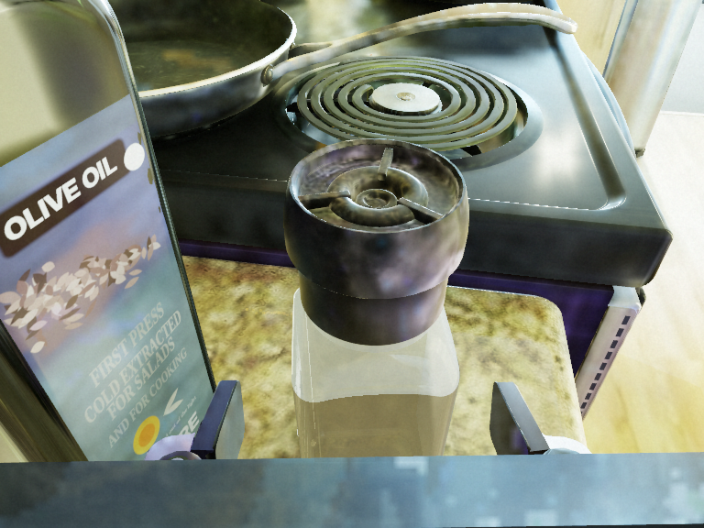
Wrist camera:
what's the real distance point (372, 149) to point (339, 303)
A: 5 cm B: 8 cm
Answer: A
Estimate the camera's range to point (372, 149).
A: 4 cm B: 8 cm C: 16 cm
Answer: C
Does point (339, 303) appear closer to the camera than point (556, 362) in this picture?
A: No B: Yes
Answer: B
